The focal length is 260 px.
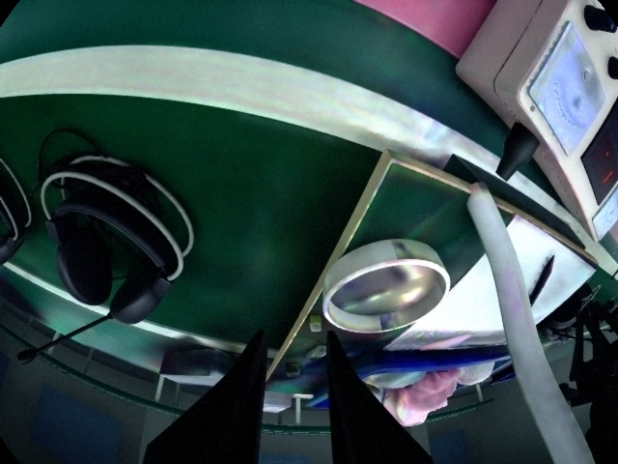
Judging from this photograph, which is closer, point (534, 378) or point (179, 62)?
point (534, 378)

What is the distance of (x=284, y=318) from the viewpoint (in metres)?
0.35

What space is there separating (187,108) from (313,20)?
10.6 cm

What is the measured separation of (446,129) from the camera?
0.16 metres

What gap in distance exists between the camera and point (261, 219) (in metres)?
0.23

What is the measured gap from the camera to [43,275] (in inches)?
12.31

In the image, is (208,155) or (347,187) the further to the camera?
(347,187)

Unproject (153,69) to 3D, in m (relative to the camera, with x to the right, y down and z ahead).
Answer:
(-0.108, -0.113, 0.128)

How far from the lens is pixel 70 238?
186 mm

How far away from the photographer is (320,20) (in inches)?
4.67

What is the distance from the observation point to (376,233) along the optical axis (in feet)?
0.50

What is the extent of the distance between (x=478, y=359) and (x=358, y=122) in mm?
349

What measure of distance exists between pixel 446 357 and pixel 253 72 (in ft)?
1.27

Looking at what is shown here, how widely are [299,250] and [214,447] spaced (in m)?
0.21

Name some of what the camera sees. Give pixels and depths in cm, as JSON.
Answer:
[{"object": "round white ring", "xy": [399, 280], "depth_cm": 17.6}, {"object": "white curved tube", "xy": [547, 392], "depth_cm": 6.2}, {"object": "blue tray", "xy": [383, 359], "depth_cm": 26.9}, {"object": "black headset", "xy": [93, 270], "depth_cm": 21.9}]

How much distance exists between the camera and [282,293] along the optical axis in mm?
304

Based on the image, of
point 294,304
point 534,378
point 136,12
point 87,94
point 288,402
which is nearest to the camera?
point 534,378

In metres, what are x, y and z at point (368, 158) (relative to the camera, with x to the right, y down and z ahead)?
(0.045, -0.057, 0.186)
